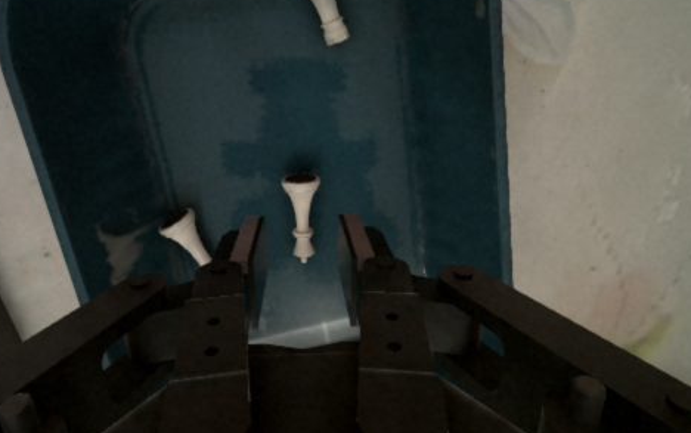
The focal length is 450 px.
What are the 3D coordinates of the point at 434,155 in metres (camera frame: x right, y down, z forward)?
(0.040, -0.028, 0.211)

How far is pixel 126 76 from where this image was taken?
0.196 meters

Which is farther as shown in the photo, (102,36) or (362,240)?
(102,36)

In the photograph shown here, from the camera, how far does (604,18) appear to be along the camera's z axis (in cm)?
21.7

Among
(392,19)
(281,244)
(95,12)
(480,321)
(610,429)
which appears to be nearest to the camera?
(610,429)

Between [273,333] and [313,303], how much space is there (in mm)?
28

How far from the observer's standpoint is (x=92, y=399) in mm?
89

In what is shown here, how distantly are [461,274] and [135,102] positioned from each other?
16.8 cm

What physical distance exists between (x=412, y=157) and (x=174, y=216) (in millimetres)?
120

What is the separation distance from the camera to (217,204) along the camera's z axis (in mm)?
220

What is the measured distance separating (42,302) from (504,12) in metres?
0.275

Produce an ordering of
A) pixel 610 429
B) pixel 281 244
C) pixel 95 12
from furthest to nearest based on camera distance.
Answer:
pixel 281 244 → pixel 95 12 → pixel 610 429

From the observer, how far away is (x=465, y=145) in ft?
0.596

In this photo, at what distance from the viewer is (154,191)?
212 mm

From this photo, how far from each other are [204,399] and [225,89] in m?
0.169

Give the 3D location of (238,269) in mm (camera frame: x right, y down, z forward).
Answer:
(-28, 14, 115)

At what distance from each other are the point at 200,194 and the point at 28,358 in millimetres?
143

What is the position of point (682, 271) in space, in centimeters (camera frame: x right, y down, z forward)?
(18.3, 2.9, 26.3)

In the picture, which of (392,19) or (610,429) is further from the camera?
(392,19)

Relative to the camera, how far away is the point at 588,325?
0.878 ft

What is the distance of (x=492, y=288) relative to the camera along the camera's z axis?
0.356 feet

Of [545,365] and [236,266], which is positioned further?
[236,266]

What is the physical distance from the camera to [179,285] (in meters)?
0.116
